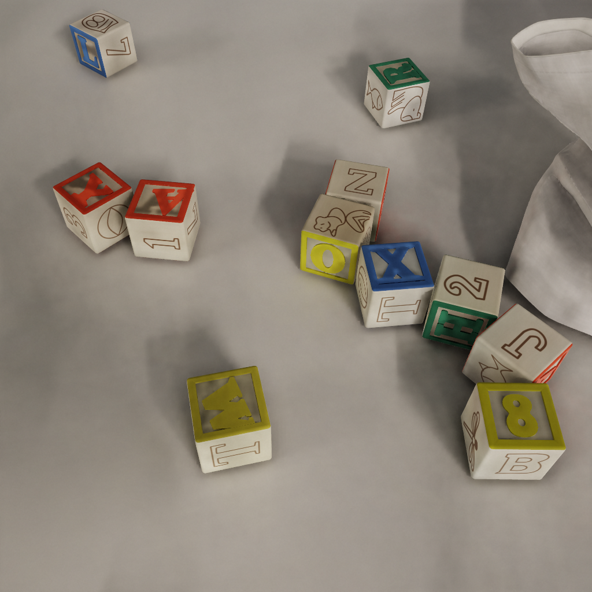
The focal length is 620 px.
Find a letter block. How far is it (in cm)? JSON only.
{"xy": [220, 426], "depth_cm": 24.1}
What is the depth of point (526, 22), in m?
0.504
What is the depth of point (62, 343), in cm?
30.1
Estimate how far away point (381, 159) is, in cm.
39.2
